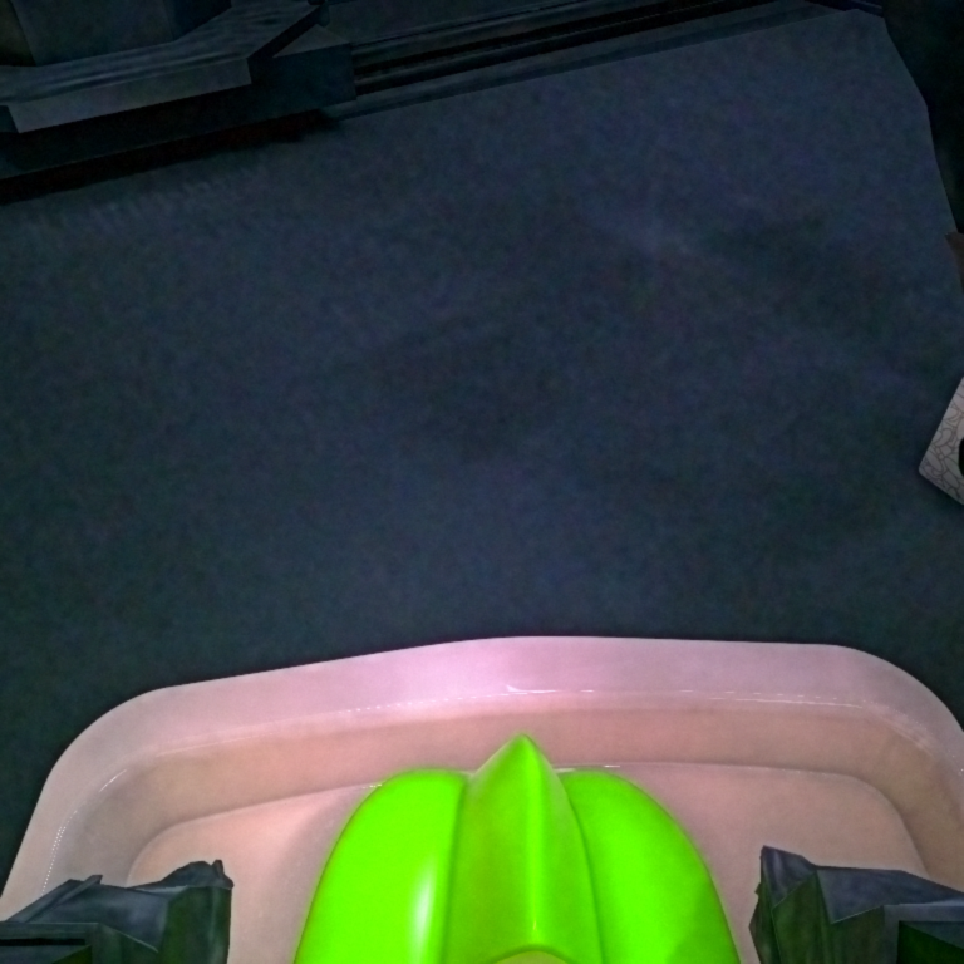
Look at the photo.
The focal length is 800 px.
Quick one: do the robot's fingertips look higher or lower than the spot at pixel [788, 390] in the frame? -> The robot's fingertips are lower in the frame.
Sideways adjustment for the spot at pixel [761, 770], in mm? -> It comes to 47mm right.
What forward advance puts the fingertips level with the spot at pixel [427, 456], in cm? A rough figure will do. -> Roughly 11cm.
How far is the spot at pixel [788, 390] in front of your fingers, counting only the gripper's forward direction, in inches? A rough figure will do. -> About 5in, forward only.
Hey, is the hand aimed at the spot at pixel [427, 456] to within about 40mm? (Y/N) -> N
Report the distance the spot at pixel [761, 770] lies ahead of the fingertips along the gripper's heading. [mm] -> Approx. 39mm.
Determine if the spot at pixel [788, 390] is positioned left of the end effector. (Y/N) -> N
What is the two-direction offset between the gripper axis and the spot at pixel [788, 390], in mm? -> The gripper should go 82mm right and 65mm up.
